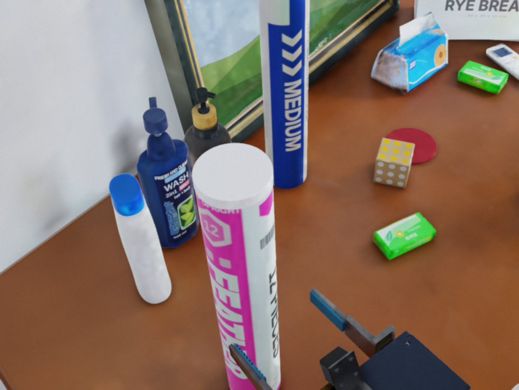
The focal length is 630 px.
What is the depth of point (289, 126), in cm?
95.0
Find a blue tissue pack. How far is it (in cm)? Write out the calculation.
Position in the image: (409, 72)
Edge pixels: (380, 82), (446, 33)
Apparent size = √((446 - 380)² + (82 - 33)²) = 82 px
Physical size ≈ 15.8 cm
Depth = focal length · physical size / apparent size = 630 · 15.8 / 82 = 121.4 cm
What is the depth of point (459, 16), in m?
1.274
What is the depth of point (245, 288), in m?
0.605
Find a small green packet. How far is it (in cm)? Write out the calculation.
Position in the image: (401, 236)
Edge pixels: (378, 247), (429, 223)
Apparent size = √((429 - 378)² + (247 - 223)²) = 56 px
Physical size ≈ 8.8 cm
Depth = focal length · physical size / apparent size = 630 · 8.8 / 56 = 99.0 cm
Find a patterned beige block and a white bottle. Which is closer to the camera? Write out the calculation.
Patterned beige block: pixel (392, 172), depth ≈ 102.3 cm
White bottle: pixel (151, 280), depth ≈ 87.6 cm
Comparison: 87.6 < 102.3
Closer: white bottle
